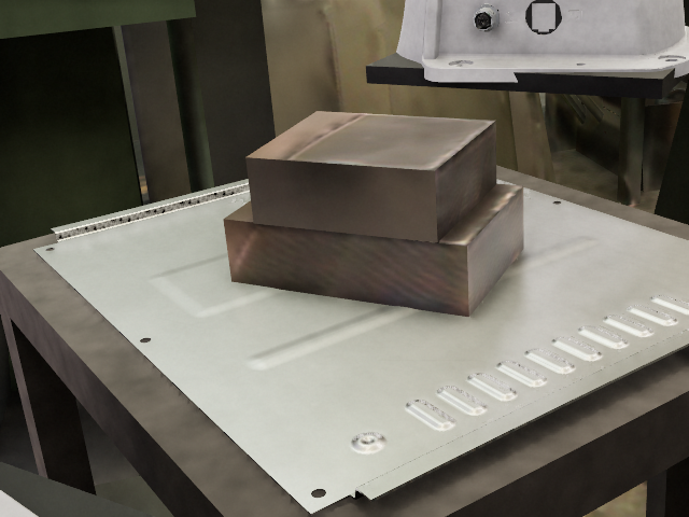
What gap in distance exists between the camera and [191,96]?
1153 millimetres

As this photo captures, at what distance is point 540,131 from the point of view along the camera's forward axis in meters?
2.170

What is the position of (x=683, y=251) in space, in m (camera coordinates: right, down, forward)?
(0.152, -0.003, 0.429)

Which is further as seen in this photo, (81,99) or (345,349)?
(81,99)

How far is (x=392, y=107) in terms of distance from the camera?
1702 mm

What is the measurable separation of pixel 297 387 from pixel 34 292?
6.56 inches

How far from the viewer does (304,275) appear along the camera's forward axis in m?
0.415

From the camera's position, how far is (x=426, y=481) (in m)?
0.291

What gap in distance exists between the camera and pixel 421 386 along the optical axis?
33.9 centimetres

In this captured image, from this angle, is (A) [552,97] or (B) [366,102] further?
(A) [552,97]

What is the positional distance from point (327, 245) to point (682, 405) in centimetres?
15.4

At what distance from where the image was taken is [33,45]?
3.800ft

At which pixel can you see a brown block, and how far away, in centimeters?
(461, 279), 38.0 centimeters

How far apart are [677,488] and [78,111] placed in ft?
2.702

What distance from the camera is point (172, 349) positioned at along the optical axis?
14.91 inches

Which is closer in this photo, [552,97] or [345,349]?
[345,349]

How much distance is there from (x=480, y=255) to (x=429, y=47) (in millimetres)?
296

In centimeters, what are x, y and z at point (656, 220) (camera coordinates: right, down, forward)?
(15.3, -1.9, 47.1)
